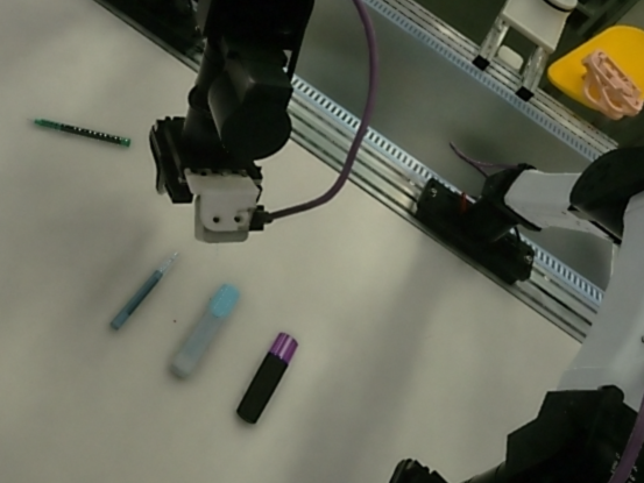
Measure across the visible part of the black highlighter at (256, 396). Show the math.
Physical size ~ 7.6 cm
Opposite edges: (244, 419), (279, 356)
Size in pixels = sqrt((279 - 244)**2 + (419 - 356)**2) = 72 px
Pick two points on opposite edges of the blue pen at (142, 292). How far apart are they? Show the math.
Physical size ~ 8.1 cm
Opposite edges: (113, 328), (160, 271)
Size in pixels = sqrt((160 - 113)**2 + (328 - 271)**2) = 74 px
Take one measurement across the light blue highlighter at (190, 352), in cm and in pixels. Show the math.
Physical size ~ 7.2 cm
Opposite edges: (177, 373), (214, 316)
Size in pixels = sqrt((214 - 177)**2 + (373 - 316)**2) = 68 px
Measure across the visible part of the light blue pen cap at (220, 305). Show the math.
Physical size ~ 4.2 cm
Opposite edges: (214, 316), (233, 286)
Size in pixels = sqrt((233 - 214)**2 + (316 - 286)**2) = 36 px
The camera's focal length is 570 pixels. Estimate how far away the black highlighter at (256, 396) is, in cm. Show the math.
Depth = focal length * physical size / size in pixels = 570 * 7.6 / 72 = 60.2 cm
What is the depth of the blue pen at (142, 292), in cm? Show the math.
Depth = focal length * physical size / size in pixels = 570 * 8.1 / 74 = 62.4 cm
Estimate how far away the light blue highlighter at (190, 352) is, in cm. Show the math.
Depth = focal length * physical size / size in pixels = 570 * 7.2 / 68 = 60.4 cm
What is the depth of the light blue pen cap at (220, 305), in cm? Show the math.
Depth = focal length * physical size / size in pixels = 570 * 4.2 / 36 = 66.5 cm
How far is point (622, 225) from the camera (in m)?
0.497
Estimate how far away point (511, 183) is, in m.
0.744
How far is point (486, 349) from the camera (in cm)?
77.5
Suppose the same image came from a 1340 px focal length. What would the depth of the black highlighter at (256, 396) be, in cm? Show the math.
Depth = focal length * physical size / size in pixels = 1340 * 7.6 / 72 = 141.4 cm
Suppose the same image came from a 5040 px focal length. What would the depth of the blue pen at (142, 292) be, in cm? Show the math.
Depth = focal length * physical size / size in pixels = 5040 * 8.1 / 74 = 551.7 cm
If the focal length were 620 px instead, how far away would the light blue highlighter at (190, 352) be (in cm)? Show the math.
Depth = focal length * physical size / size in pixels = 620 * 7.2 / 68 = 65.6 cm
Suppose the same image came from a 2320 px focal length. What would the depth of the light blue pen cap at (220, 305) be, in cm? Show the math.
Depth = focal length * physical size / size in pixels = 2320 * 4.2 / 36 = 270.7 cm
